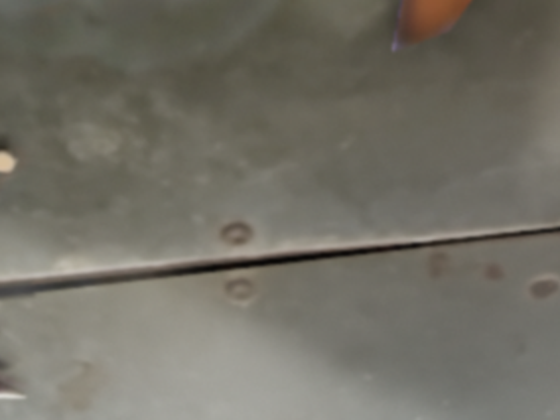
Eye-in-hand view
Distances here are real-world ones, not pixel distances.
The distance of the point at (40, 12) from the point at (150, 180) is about 6 cm.
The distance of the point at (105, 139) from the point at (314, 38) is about 6 cm.
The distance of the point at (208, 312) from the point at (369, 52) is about 10 cm.
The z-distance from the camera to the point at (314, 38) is 24 cm.
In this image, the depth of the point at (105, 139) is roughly 25 cm.
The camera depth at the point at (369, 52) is 24 cm.
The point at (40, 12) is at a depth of 23 cm.
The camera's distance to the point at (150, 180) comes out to 26 cm.
